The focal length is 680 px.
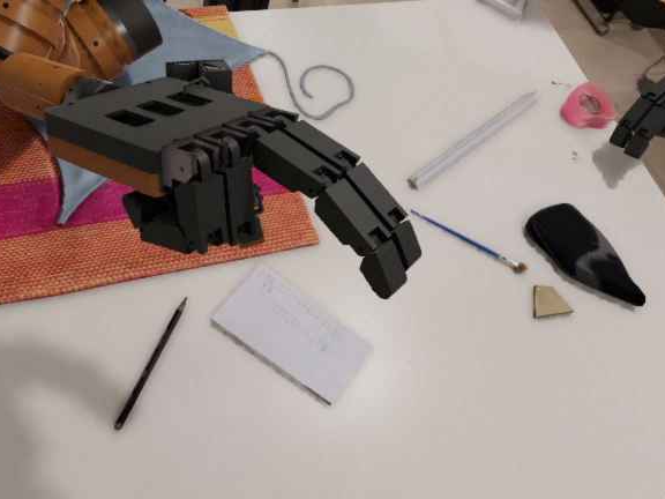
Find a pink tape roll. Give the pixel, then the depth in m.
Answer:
(590,95), 1.193 m

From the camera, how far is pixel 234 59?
1.04 m

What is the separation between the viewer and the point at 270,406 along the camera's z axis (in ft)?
2.61

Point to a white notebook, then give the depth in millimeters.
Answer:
(284, 312), 851 millimeters

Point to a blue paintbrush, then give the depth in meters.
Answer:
(521,266), 0.989 meters

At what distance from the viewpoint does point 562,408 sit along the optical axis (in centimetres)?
90.0

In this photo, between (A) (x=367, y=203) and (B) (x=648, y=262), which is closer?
(A) (x=367, y=203)

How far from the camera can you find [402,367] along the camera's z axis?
86.6 cm

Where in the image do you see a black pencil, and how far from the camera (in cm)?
(155, 355), 77.8 cm

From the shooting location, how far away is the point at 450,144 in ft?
3.56

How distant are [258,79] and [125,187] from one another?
294 mm

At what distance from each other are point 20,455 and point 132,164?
418 mm

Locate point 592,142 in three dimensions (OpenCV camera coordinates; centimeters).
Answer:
(44.2, -18.2, 117.7)

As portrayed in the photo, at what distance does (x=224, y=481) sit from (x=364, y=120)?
0.58 m

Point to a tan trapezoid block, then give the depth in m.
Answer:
(552, 300), 0.971 m

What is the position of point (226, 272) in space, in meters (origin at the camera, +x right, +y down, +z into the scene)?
(-0.136, 0.029, 0.867)

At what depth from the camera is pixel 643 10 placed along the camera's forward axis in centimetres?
129.0

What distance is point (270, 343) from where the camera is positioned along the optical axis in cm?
82.5

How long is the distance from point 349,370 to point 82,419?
0.31m

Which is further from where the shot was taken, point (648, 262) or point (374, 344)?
point (648, 262)

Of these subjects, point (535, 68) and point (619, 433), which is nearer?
point (619, 433)

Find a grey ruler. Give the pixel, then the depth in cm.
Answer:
(461,150), 106.8 cm

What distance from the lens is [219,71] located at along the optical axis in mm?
556
